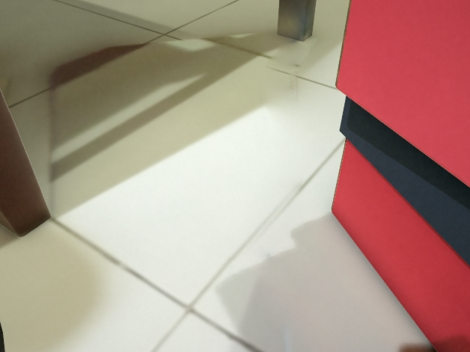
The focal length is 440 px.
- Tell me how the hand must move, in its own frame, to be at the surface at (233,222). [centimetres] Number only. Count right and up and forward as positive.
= (-0.7, -8.4, 21.6)
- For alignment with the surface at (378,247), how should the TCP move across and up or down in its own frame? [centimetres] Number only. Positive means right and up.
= (8.5, -8.0)
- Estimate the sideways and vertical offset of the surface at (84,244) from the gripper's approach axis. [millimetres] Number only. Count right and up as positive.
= (-107, -90)
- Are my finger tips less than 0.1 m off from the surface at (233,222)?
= no
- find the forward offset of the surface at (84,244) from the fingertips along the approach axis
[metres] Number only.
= 0.194
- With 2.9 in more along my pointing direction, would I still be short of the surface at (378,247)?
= yes
